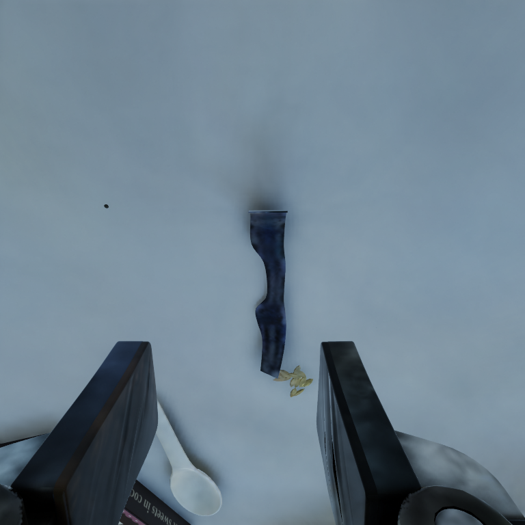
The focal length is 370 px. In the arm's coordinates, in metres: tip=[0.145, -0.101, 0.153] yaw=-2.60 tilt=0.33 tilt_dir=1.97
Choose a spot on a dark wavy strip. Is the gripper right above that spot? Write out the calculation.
Dark wavy strip: pixel (268, 318)
Going straight down, the gripper lands at: (256, 232)
Offset right in the picture ≈ 0.005 m
Offset up in the picture ≈ -0.045 m
Picture right, in the arm's axes = (cos(yaw), sin(yaw)) = (cos(-2.60), sin(-2.60)) = (-0.857, -0.516)
Picture up, in the arm's axes = (-sin(yaw), cos(yaw)) = (0.516, -0.857)
Move = offset right * picture right + offset up * picture up = 0.005 * (-0.857, -0.516) + (-0.045) * (0.516, -0.857) = (-0.028, 0.036) m
Target = tip + move = (0.145, -0.101) + (-0.028, 0.036) = (0.117, -0.065) m
Length of the move = sqrt((-0.028)^2 + 0.036^2) = 0.046 m
Lined up (within 0.02 m)? 0.046 >= 0.02, so no
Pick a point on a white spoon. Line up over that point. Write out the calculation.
White spoon: pixel (208, 501)
Going straight down, the gripper lands at: (256, 232)
Offset right in the picture ≈ -0.036 m
Offset up in the picture ≈ -0.219 m
Picture right, in the arm's axes = (cos(yaw), sin(yaw)) = (cos(-2.60), sin(-2.60)) = (-0.857, -0.516)
Picture up, in the arm's axes = (-sin(yaw), cos(yaw)) = (0.516, -0.857)
Move = offset right * picture right + offset up * picture up = -0.036 * (-0.857, -0.516) + (-0.219) * (0.516, -0.857) = (-0.082, 0.206) m
Target = tip + move = (0.145, -0.101) + (-0.082, 0.206) = (0.063, 0.105) m
Length of the move = sqrt((-0.082)^2 + 0.206^2) = 0.222 m
Lined up already (within 0.02 m)? 0.222 >= 0.02, so no
